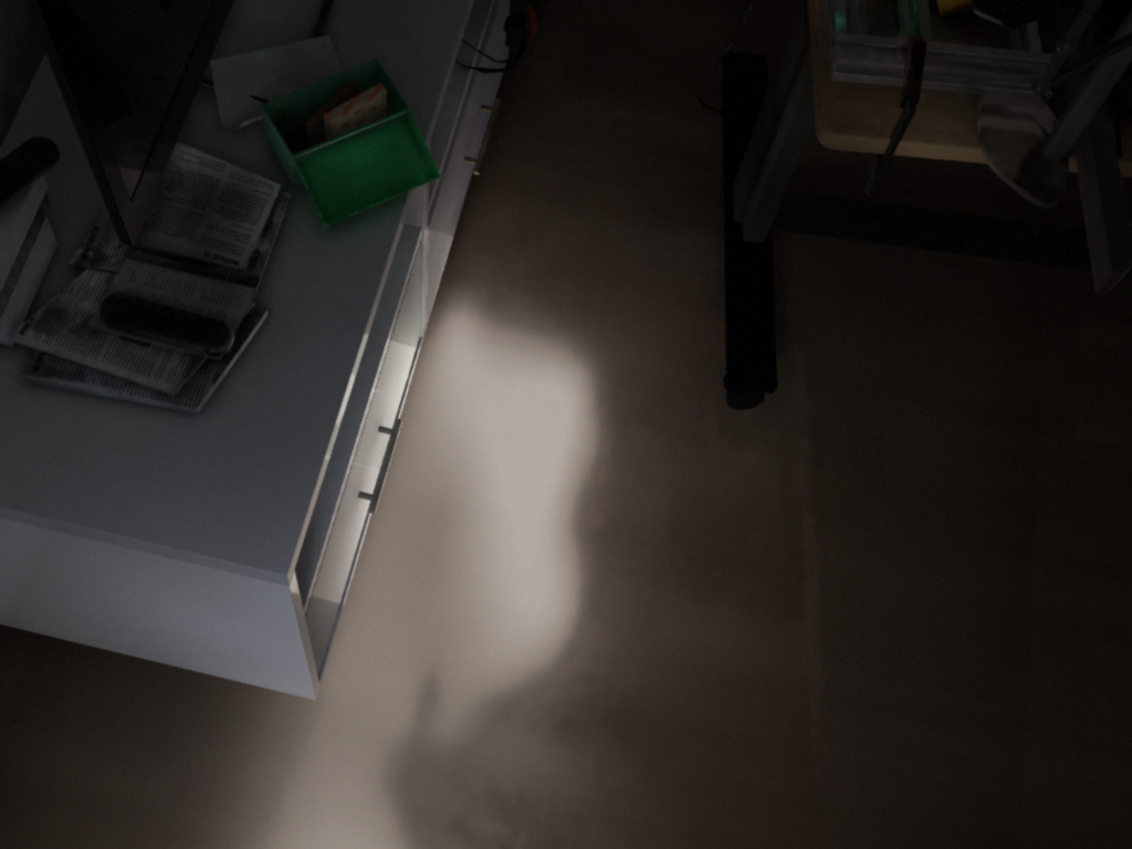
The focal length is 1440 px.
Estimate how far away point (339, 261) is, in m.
1.589
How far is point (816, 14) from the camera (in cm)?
165.7
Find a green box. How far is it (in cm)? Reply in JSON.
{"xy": [357, 165], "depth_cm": 159.6}
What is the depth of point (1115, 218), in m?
1.516
